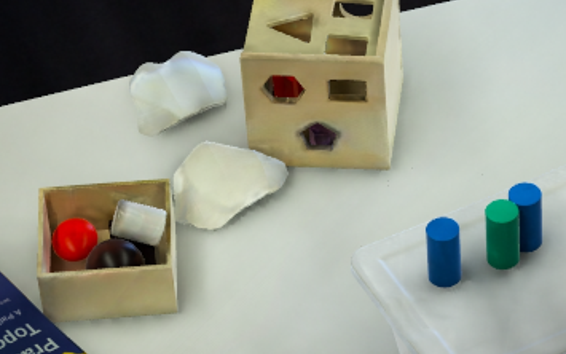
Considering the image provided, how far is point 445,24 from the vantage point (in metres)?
3.254

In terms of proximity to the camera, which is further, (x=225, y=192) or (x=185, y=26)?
(x=185, y=26)

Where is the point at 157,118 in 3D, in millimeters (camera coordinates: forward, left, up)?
(3166, 125, 58)

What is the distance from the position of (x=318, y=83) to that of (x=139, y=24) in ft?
4.759

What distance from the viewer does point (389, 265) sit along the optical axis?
2829 mm

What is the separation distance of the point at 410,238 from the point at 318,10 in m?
0.325

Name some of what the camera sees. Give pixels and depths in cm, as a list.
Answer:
- wooden shape sorter cube (346, 83): 319.0 cm
- white cylinder (129, 214): 296.0 cm
- blue cylinder (445, 252): 277.1 cm
- red ball (69, 232): 301.5 cm

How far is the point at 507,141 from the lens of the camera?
3.119 m

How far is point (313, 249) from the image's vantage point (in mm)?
3025

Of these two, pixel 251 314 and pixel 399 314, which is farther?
pixel 251 314

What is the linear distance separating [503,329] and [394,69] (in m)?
0.427

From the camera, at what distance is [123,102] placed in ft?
10.491

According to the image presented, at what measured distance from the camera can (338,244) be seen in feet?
9.932

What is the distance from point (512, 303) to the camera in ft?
9.141

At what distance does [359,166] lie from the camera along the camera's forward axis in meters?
3.099

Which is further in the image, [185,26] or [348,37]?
[185,26]

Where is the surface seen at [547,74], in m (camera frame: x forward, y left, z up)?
(3.188, -0.265, 0.103)

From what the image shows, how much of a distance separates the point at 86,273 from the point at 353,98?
31.7 cm
